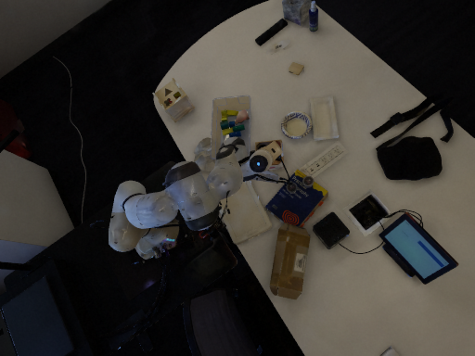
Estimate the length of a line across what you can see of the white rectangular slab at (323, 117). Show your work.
Actual size ≈ 11.7 cm
Edges: (311, 120), (335, 116)
Size in the image = √((335 − 311)² + (120 − 116)²) = 24 px
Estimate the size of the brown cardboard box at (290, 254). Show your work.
Actual size ≈ 31.2 cm
Edges: (284, 297), (295, 225)
Size in the image = √((295 − 284)² + (297 − 225)²) = 73 px
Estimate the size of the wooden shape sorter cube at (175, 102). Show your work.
Actual size ≈ 19.3 cm
Edges: (163, 86), (185, 115)
Size in the image = √((185 − 163)² + (115 − 86)²) = 36 px
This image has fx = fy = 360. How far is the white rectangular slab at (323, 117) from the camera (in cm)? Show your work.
Distance from the camera = focal length × actual size ÷ size in the image = 360 × 11.7 ÷ 24 = 175.5 cm
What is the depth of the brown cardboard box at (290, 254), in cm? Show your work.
Distance from the camera = focal length × actual size ÷ size in the image = 360 × 31.2 ÷ 73 = 153.9 cm
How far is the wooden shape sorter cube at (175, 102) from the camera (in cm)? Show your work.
Distance from the camera = focal length × actual size ÷ size in the image = 360 × 19.3 ÷ 36 = 193.0 cm
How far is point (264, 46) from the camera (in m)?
2.00
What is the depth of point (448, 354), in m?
1.40
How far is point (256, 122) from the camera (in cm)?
187.6
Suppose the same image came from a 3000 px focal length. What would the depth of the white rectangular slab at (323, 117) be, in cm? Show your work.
Distance from the camera = focal length × actual size ÷ size in the image = 3000 × 11.7 ÷ 24 = 1462.5 cm
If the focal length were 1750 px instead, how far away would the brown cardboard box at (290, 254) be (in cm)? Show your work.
Distance from the camera = focal length × actual size ÷ size in the image = 1750 × 31.2 ÷ 73 = 747.9 cm
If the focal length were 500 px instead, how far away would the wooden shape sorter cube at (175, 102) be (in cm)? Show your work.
Distance from the camera = focal length × actual size ÷ size in the image = 500 × 19.3 ÷ 36 = 268.1 cm
